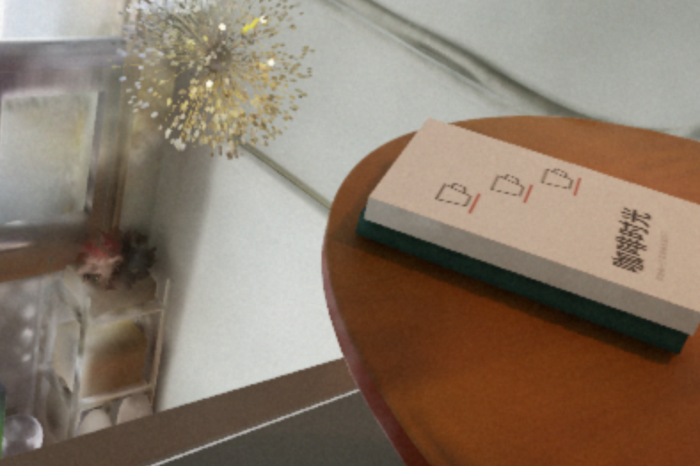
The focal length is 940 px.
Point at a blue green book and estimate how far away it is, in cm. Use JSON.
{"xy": [601, 315], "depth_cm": 58.0}
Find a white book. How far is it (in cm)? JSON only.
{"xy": [505, 219], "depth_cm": 60.3}
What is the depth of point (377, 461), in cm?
128.7
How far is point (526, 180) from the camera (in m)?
0.657
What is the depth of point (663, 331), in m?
0.570
